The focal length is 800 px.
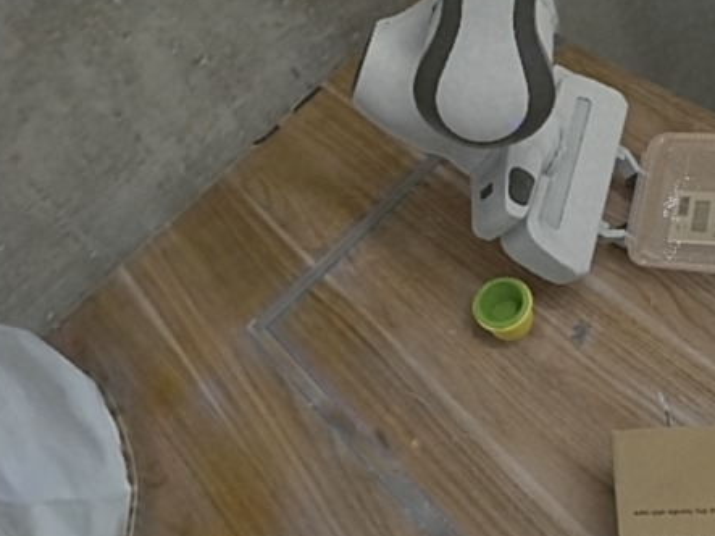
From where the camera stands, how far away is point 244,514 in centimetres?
77.1

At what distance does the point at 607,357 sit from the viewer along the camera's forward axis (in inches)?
27.52

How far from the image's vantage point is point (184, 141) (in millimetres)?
970

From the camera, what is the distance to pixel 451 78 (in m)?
0.535

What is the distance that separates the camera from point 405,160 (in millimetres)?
908

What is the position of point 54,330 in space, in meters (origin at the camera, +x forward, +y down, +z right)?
(0.998, 0.073, -0.361)

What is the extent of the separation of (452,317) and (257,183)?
332mm

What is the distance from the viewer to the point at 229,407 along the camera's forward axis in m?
0.837

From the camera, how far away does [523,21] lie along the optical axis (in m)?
0.509

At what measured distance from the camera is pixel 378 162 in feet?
3.031

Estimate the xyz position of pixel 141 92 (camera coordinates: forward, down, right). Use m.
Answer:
(0.903, -0.195, -0.237)

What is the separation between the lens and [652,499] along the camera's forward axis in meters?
0.545

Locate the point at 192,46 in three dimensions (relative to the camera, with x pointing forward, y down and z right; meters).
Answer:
(0.905, -0.250, -0.182)

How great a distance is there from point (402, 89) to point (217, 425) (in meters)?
0.399
